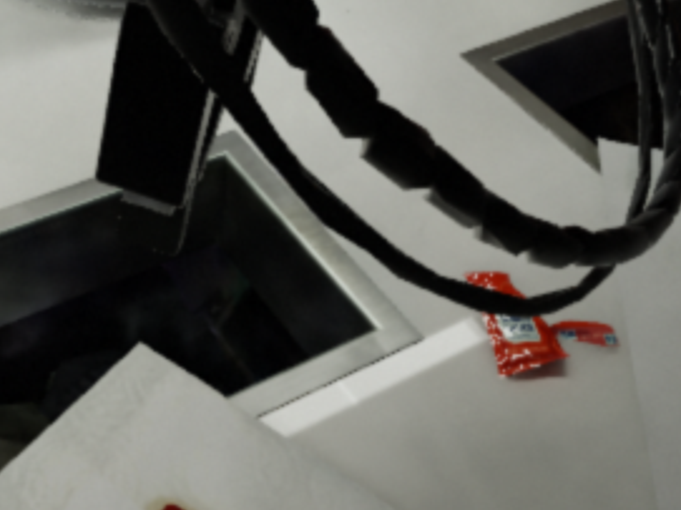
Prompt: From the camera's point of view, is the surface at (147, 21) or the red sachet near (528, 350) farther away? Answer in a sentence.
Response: The red sachet near (528, 350) sits farther back.

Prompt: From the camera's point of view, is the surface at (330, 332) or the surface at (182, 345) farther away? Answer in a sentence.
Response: The surface at (182, 345) sits farther back.

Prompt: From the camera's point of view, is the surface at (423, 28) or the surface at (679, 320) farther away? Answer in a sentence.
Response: The surface at (423, 28) sits farther back.

